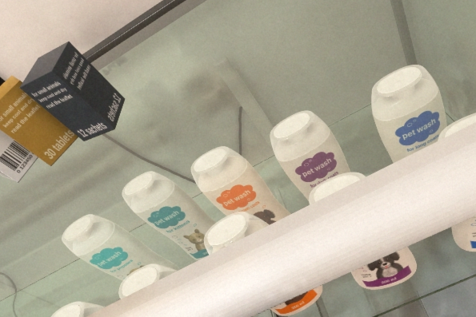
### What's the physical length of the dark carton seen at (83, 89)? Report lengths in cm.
roughly 12.9 cm

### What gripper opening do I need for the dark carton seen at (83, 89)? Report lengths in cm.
roughly 8.2 cm

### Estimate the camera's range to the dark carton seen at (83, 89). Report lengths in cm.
roughly 47.8 cm

